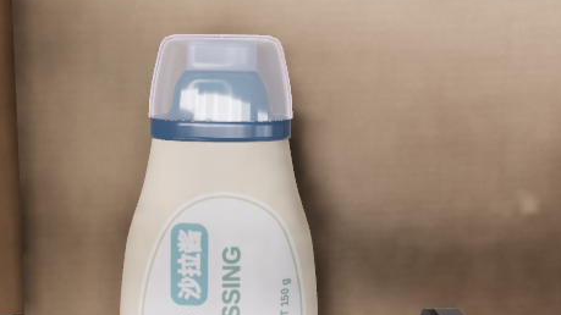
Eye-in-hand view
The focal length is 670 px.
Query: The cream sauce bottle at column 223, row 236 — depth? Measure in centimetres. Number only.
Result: 23.2
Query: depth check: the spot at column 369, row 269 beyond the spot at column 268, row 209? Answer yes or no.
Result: yes
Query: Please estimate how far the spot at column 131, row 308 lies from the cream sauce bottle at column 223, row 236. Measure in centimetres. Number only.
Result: 4.4
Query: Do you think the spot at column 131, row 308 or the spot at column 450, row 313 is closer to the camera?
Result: spot at column 450, row 313
